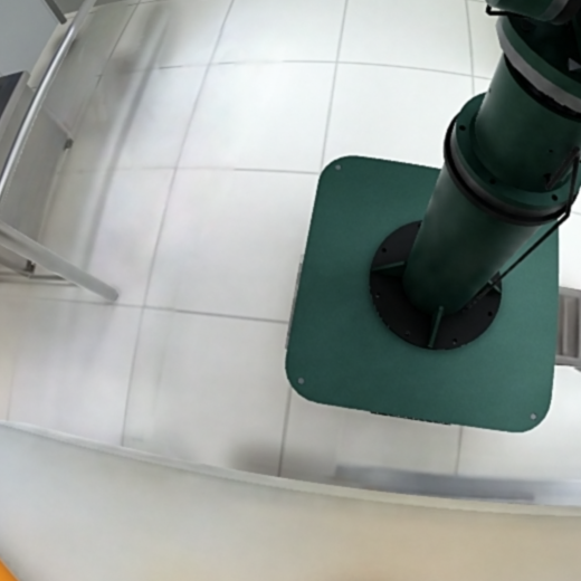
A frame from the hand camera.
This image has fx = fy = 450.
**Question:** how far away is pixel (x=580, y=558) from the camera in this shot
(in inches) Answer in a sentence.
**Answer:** Looking through the camera, pixel (x=580, y=558) is about 4.5 inches away.

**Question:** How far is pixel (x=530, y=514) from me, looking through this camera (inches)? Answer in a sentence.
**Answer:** Pixel (x=530, y=514) has a depth from the camera of 4.9 inches.

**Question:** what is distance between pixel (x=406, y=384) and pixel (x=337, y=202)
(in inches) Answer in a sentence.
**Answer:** Taking depth into account, pixel (x=406, y=384) and pixel (x=337, y=202) are 14.6 inches apart.

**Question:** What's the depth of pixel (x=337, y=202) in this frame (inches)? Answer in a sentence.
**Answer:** Relative to the camera, pixel (x=337, y=202) sits at a depth of 34.2 inches.

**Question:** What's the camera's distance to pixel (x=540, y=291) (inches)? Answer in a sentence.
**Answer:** Pixel (x=540, y=291) sits 30.5 inches from the camera.

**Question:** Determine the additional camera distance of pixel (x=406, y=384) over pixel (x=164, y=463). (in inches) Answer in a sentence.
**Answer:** Compared with pixel (x=164, y=463), pixel (x=406, y=384) is farther from the lens by 23.9 inches.

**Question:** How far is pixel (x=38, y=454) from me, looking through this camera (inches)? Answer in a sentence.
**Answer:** By my estimate, pixel (x=38, y=454) is 5.8 inches from the camera.

